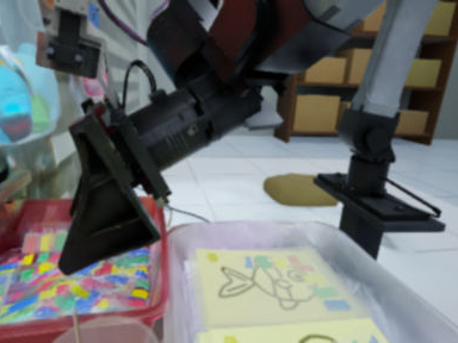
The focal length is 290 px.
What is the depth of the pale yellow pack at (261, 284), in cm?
24.5
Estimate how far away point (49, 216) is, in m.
0.344
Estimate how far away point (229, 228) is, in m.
0.308
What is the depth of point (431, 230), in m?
0.429
